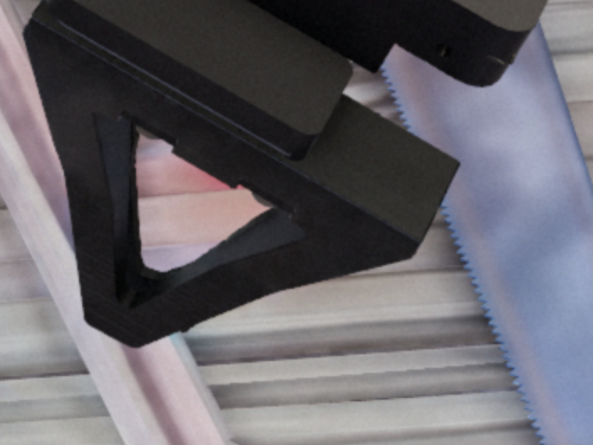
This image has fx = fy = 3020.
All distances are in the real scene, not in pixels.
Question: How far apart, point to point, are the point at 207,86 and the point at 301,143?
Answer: 0.016 m.

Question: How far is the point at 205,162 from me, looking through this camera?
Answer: 0.459 m.

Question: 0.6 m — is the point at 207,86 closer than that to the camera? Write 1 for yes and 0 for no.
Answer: 1

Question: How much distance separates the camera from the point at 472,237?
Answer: 0.829 m.

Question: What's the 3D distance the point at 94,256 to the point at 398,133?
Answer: 0.065 m.

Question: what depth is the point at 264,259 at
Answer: 0.479 m.

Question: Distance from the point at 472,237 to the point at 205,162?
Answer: 0.375 m.

